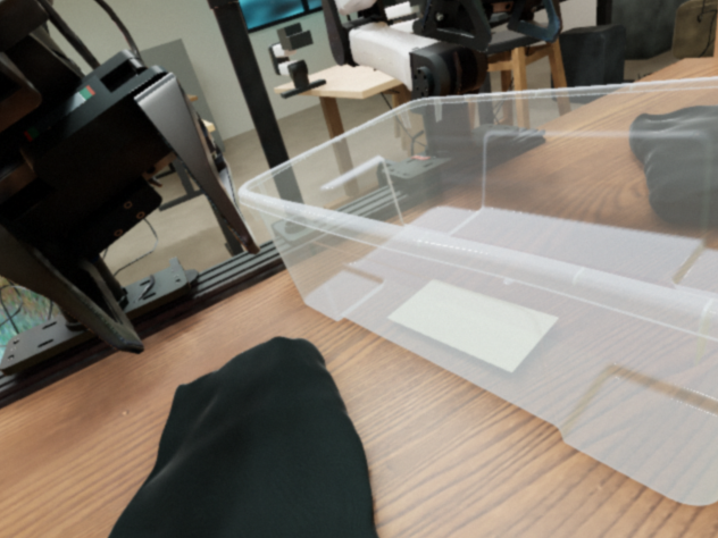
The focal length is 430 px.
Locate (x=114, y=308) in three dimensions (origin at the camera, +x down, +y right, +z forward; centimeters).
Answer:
(1.8, -11.3, 19.1)

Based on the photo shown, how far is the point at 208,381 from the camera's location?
0.35 metres

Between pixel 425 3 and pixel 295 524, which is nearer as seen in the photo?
pixel 295 524

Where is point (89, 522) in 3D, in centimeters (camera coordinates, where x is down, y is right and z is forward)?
(17.7, -18.8, 29.0)

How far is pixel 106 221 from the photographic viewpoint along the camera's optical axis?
0.21 meters

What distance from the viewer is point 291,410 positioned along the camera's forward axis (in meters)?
0.29

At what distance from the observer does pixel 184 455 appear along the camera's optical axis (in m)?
0.29

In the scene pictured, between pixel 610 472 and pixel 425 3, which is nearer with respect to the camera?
pixel 610 472

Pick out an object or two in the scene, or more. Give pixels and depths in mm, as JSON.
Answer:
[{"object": "clear plastic container", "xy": [532, 211], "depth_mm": 481}]

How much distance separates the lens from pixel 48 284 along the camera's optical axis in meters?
0.16

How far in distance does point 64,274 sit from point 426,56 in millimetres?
478

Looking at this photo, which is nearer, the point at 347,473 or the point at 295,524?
the point at 295,524

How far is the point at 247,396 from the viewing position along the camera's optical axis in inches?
12.16

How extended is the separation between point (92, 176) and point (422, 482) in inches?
9.72

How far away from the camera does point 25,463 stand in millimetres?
352

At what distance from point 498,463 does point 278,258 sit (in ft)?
1.11

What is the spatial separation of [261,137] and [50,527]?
40.7 centimetres

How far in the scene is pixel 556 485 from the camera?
0.25m
